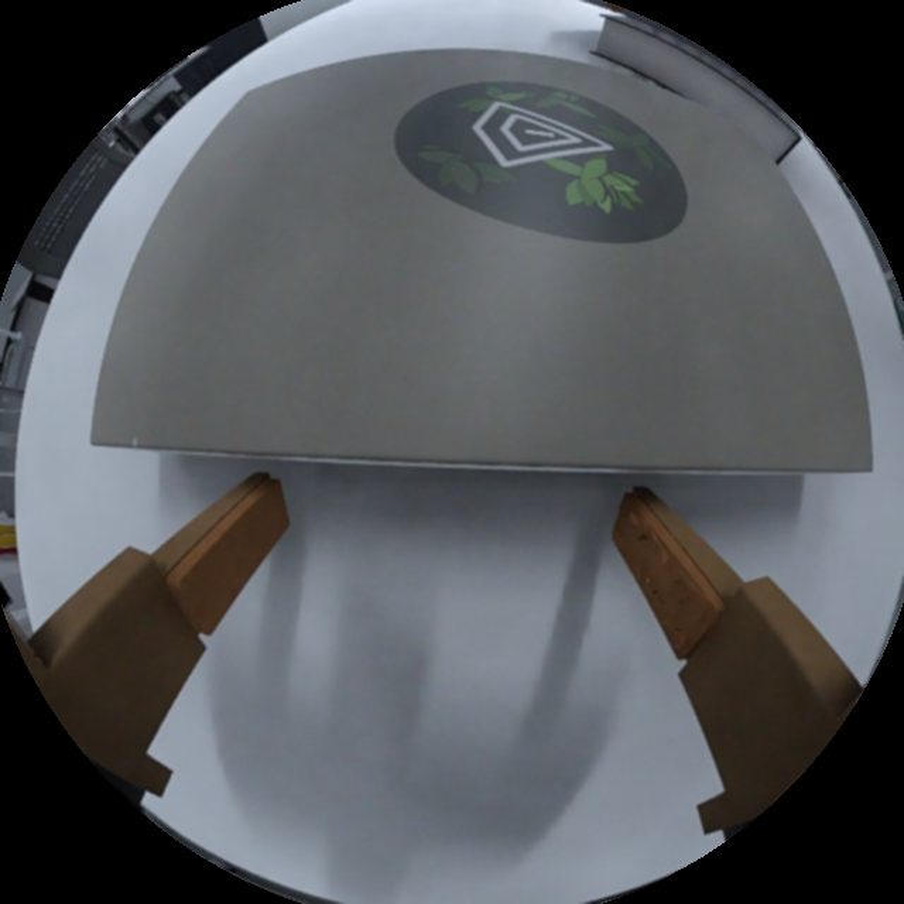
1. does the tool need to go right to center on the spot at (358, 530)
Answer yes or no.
No.
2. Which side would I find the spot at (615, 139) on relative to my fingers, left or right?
Right.
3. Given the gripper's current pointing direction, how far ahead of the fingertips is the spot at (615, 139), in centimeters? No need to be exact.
Roughly 2 cm.
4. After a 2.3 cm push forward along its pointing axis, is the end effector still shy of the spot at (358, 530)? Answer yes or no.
No.
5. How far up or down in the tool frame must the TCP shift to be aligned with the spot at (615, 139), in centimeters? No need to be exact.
Up by 9 cm.
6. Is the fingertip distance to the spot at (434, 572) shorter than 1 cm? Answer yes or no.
No.
